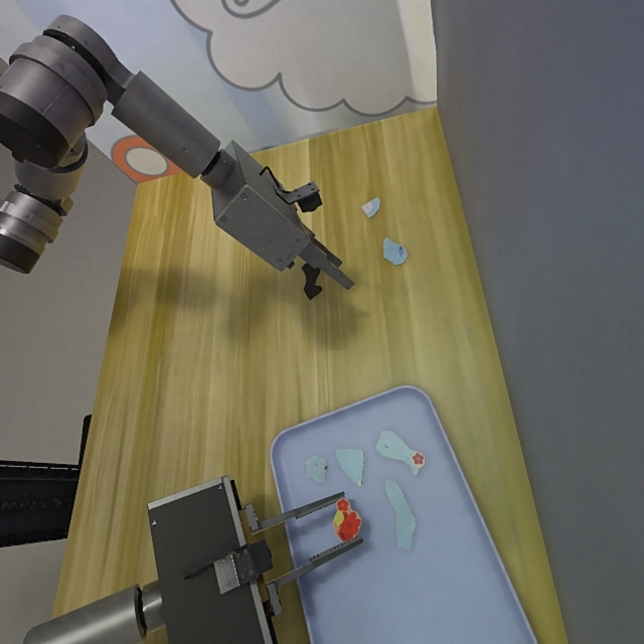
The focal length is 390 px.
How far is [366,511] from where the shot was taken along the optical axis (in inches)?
17.33

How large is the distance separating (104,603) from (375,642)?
0.263 metres

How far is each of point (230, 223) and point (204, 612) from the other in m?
0.328

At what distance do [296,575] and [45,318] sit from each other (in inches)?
76.63

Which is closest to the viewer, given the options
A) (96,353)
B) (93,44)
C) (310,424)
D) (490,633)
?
(93,44)

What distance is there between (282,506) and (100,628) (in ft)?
0.658

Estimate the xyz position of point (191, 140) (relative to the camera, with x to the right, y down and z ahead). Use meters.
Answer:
(-0.114, -0.158, 0.336)

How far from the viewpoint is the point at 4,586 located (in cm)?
135.1

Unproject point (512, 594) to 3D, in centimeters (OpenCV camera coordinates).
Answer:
(18.2, 26.0, 36.9)

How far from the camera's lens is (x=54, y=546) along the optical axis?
4.440 ft

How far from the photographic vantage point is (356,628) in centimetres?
40.1

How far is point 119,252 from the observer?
1841mm

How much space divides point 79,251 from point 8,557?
132.0 cm

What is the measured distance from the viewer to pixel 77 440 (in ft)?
4.912

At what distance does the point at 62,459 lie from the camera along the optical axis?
58.40 inches

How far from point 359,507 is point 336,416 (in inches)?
4.22

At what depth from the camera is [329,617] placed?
0.412 metres

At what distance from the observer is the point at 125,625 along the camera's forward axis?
1.023 feet

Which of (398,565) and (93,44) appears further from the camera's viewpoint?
(398,565)

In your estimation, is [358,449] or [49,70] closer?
[49,70]

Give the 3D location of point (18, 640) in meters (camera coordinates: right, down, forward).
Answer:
(-0.993, 1.042, 1.263)

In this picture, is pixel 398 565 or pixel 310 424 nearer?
pixel 398 565

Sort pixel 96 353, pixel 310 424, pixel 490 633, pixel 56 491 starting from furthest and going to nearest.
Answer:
pixel 96 353, pixel 56 491, pixel 310 424, pixel 490 633
